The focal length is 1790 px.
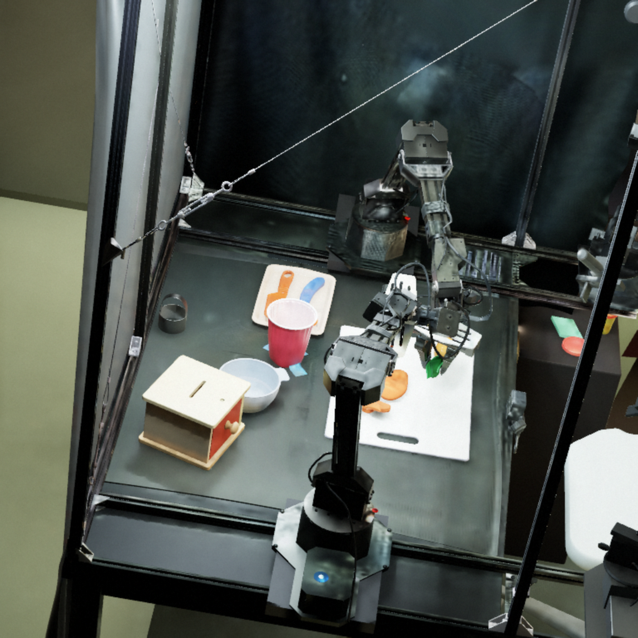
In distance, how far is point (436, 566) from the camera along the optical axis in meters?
3.15

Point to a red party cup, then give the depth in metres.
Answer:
(284,346), 3.507 metres

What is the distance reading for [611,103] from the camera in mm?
3888

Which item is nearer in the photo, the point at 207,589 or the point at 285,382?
the point at 207,589

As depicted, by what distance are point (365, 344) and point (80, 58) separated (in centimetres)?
233.4

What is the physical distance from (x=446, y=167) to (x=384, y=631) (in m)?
0.95

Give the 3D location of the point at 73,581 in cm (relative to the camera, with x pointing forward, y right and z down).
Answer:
(307.9, -42.1, 45.0)

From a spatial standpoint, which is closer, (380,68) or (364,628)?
(364,628)

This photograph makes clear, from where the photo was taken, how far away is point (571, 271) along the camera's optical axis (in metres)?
4.07

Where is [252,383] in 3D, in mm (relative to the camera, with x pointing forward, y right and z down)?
(3485, -130, 125)

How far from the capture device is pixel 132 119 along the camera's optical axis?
292.4 centimetres

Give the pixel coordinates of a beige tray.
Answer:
(269, 287)

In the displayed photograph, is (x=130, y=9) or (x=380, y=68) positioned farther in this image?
(x=380, y=68)

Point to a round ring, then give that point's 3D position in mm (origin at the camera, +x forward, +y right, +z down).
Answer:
(174, 311), at (3619, -292, -16)

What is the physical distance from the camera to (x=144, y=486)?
321.1 centimetres

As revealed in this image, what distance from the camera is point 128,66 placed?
2504 mm

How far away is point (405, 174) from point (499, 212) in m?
0.56

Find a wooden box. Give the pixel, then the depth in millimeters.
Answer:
(200, 409), 3235 millimeters

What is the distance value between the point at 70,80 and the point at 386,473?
6.822ft

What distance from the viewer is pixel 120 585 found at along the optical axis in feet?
9.97

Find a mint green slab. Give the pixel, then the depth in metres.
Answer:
[563, 330], 4.065 metres

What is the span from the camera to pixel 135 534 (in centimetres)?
311.3
